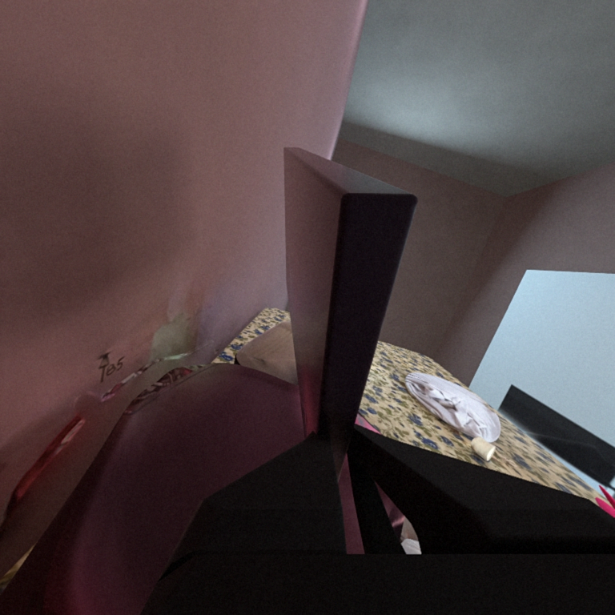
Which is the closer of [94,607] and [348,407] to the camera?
[348,407]

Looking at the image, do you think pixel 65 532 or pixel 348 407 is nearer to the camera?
pixel 348 407

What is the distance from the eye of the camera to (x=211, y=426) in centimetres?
18.8

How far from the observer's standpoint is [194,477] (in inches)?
5.94

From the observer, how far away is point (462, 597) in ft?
0.07

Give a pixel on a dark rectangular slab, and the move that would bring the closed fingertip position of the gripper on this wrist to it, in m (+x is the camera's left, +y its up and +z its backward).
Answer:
(344, 228), offset (0.006, 0.067, 0.063)

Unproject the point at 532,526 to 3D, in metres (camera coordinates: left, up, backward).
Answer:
(-0.025, -0.025, -0.027)

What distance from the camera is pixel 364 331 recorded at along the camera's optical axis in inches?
1.97

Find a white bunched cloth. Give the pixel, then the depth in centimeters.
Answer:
(480, 423), 54.9 centimeters

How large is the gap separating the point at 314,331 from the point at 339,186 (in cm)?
3.9

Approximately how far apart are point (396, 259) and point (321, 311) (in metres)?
0.02

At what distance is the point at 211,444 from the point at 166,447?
29 millimetres

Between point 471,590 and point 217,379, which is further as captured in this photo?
point 217,379

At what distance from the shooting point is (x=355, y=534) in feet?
0.50

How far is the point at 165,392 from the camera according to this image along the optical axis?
200 mm

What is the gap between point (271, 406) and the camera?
0.797ft

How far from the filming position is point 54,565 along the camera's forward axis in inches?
3.96

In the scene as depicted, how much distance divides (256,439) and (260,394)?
60 mm

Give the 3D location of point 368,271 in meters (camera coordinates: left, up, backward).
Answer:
(-0.011, 0.006, -0.042)
